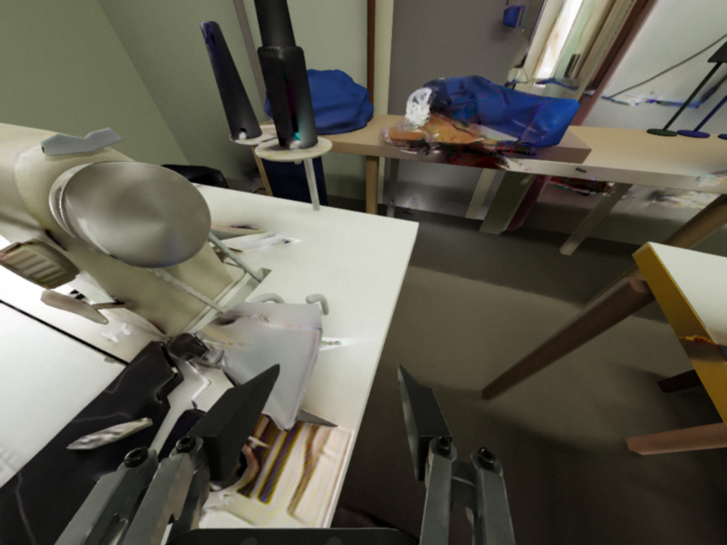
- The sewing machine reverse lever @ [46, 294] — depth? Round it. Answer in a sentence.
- The sewing machine reverse lever @ [46, 294] sits 9 in from the camera.
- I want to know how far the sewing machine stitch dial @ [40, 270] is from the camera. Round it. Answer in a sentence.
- The camera sees the sewing machine stitch dial @ [40, 270] at a depth of 7 in.
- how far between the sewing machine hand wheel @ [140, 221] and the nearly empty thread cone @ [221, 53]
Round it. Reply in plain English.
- Straight-line distance, the sewing machine hand wheel @ [140, 221] to the nearly empty thread cone @ [221, 53]: 11 in.
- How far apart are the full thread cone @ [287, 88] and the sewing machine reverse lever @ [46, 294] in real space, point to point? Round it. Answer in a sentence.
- The direct distance between the full thread cone @ [287, 88] and the sewing machine reverse lever @ [46, 294] works out to 14 in.
